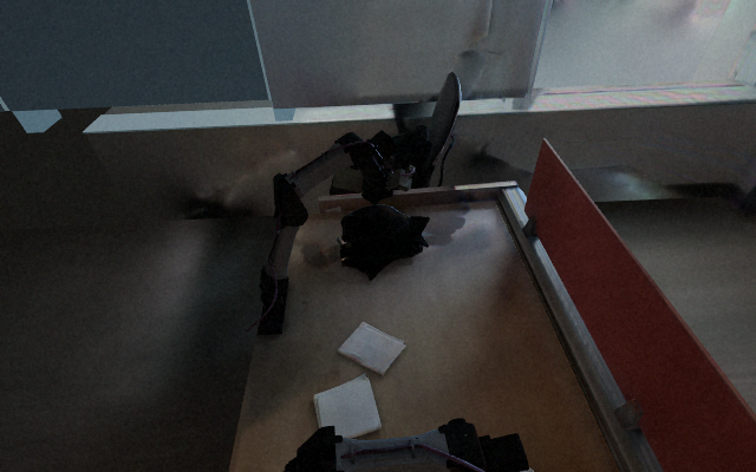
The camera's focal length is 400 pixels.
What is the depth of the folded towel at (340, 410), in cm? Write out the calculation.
True size ≈ 15.5 cm
Opposite edges: (316, 418), (374, 400)
Size in pixels = sqrt((374 - 316)^2 + (418 - 400)^2) = 61 px
Distance from the camera = focal length * true size / size in pixels = 400 * 15.5 / 61 = 101.6 cm
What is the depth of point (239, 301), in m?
2.295
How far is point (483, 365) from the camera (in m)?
1.145
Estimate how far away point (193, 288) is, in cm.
238.0
